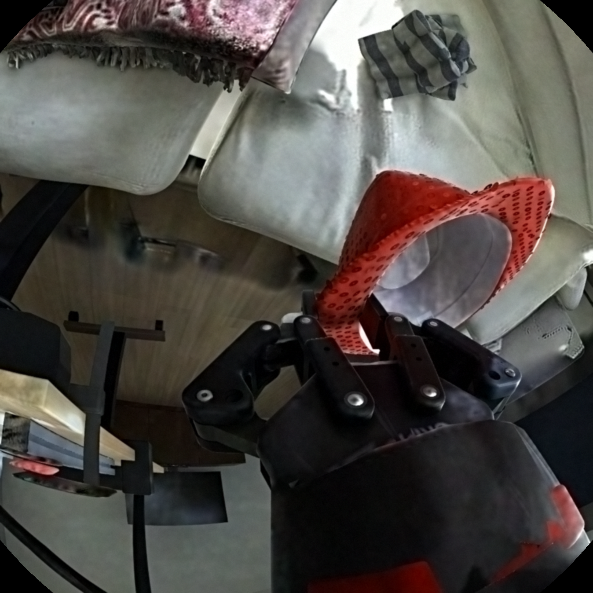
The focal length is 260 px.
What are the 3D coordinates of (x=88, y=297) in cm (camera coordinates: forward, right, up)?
(108.6, -108.6, -0.8)

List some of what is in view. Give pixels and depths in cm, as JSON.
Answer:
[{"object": "striped cloth", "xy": [412, 70], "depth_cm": 23.3}]

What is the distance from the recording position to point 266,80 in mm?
205

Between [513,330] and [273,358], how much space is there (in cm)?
174.4

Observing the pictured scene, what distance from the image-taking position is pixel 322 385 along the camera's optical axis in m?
0.085

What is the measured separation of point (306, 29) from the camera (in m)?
0.143

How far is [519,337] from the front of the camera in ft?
3.901

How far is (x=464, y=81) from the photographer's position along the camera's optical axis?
242 millimetres

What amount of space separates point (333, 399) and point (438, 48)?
36.7cm

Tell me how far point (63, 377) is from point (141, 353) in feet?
5.407

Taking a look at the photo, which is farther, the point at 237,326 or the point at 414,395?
the point at 237,326

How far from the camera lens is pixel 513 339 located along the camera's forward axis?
122.0cm

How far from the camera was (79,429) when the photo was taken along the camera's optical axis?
0.642ft

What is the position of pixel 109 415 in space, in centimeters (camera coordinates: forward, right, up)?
(90.3, -84.5, -53.8)

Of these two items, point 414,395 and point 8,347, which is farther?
point 8,347

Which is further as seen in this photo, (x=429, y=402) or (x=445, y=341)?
(x=445, y=341)

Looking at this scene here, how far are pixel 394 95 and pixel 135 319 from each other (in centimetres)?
151.1

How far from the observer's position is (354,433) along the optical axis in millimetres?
68
